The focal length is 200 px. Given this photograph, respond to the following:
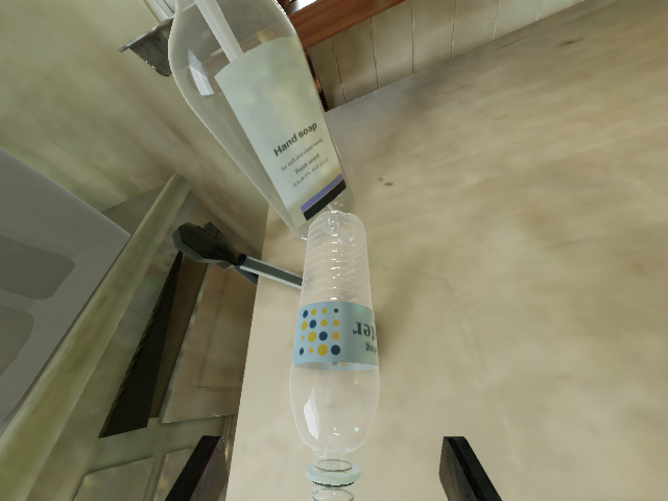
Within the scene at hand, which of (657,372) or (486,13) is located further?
(486,13)

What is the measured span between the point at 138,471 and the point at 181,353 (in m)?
0.19

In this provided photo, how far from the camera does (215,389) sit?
1.749 ft

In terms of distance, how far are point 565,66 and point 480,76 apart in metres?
0.10

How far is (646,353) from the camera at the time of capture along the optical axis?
0.12m

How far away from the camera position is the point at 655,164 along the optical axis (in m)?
0.18

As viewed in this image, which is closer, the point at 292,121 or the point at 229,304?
the point at 292,121

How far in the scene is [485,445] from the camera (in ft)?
0.41

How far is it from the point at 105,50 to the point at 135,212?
0.34 meters

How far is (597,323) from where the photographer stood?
13.6 cm

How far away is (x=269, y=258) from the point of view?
270 mm

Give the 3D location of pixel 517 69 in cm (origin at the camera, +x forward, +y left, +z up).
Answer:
(31.4, -28.3, 28.0)

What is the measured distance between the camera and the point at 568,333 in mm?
138

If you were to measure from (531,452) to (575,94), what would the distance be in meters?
0.38

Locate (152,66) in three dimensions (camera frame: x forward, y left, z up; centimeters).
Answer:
(30.8, 27.4, 27.8)

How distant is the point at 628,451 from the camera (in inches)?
4.19

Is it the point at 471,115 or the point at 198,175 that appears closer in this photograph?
the point at 471,115

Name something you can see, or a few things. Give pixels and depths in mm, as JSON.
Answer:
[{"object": "soap dispenser bottle", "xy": [289, 136], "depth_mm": 154}]
